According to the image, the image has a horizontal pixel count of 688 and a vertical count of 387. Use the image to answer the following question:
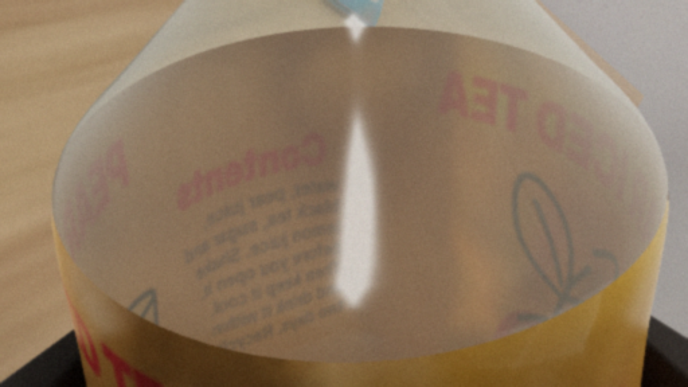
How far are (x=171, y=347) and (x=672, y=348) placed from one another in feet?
0.193

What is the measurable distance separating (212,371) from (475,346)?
20 millimetres

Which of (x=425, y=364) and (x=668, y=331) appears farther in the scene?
(x=668, y=331)

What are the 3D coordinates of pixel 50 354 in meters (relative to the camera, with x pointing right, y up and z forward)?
(-0.035, -0.019, 0.096)

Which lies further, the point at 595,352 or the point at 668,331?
the point at 668,331

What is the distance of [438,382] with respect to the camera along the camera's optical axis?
0.201 feet

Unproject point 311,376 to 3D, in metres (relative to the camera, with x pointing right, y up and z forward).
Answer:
(-0.002, -0.014, 0.060)

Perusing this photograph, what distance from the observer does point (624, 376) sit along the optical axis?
2.99 inches

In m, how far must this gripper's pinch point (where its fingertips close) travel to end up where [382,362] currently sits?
0.059

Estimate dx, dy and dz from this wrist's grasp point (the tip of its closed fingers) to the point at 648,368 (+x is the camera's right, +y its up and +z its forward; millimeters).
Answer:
(33, 0, -23)

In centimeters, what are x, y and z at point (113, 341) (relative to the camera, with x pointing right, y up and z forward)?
(-1.9, -1.3, 6.9)

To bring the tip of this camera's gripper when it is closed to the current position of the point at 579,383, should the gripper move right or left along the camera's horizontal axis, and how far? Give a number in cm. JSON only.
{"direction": "right", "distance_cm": 1.7}

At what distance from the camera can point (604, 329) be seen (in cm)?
6.8

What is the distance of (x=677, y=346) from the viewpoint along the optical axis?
0.093m

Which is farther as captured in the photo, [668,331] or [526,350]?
[668,331]

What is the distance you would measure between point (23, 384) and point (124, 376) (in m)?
0.024

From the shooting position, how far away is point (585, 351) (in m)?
0.067

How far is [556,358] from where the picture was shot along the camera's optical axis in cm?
6.5

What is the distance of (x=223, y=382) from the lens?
63 mm

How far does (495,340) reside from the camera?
0.201ft

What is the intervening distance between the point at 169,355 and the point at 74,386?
35 mm

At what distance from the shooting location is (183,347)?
6.3cm
